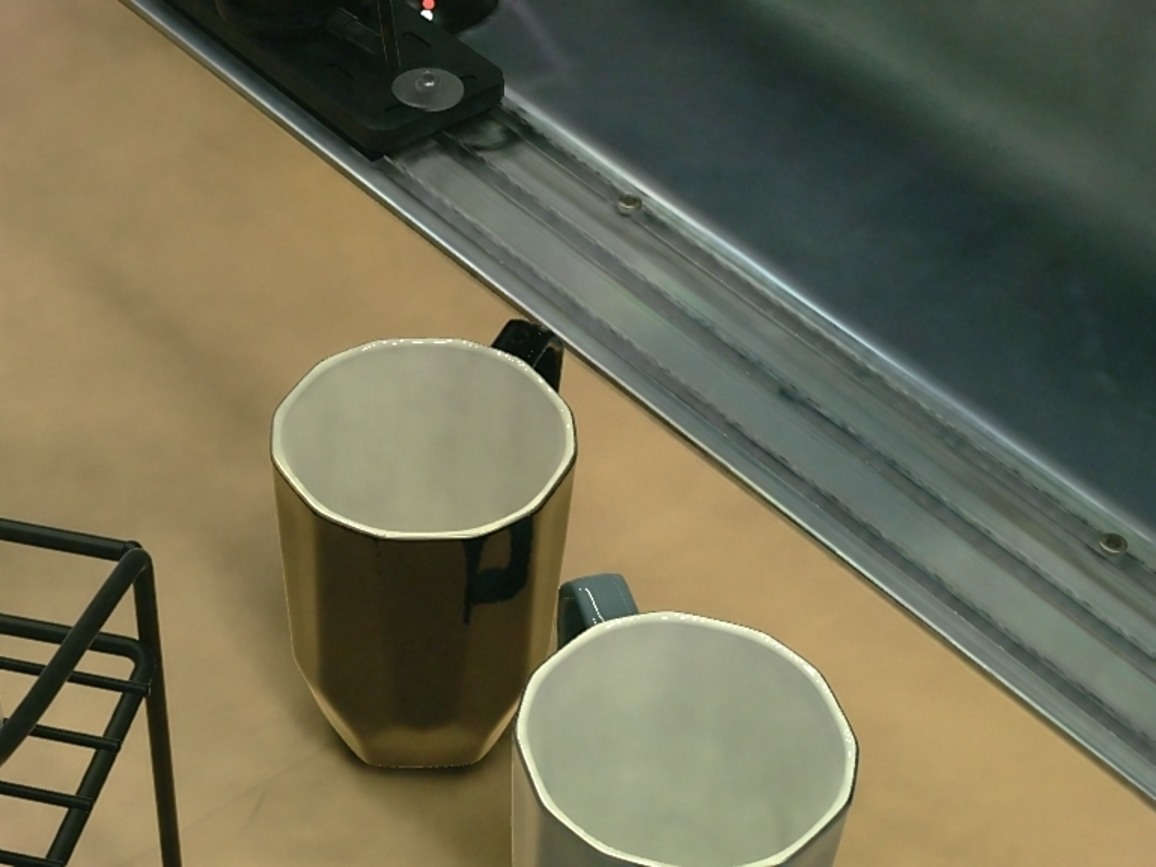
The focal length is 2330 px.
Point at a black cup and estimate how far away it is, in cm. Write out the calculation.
Location: (399, 464)
Endpoints: (411, 338), (458, 765)
Size in pixels = √((458 − 411)² + (765 − 338)²) = 430 px
Actual size ≈ 12.7 cm
Distance from the camera = focal length × actual size ÷ size in pixels = 2330 × 12.7 ÷ 430 = 68.8 cm
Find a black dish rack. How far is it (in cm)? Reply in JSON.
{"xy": [149, 687], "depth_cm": 52.7}
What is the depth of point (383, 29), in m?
0.915
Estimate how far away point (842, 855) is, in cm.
68.3
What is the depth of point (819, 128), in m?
0.966
